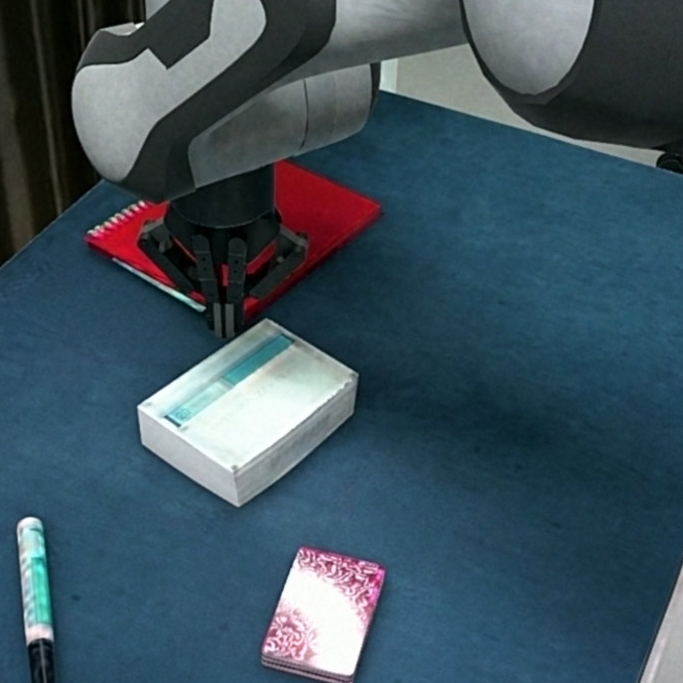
which of the teal marker at column 37, row 568 and point column 578, row 258 does the camera see from farther away
Point column 578, row 258
Given the white box at column 259, row 423 and point column 531, row 270, return the one farther from the camera.
Point column 531, row 270
How far is point column 131, row 570 from where the picture was taken?
0.869 metres
What's the depth to point column 479, row 434?
0.983 metres
depth from camera for point column 626, row 428
0.996 metres
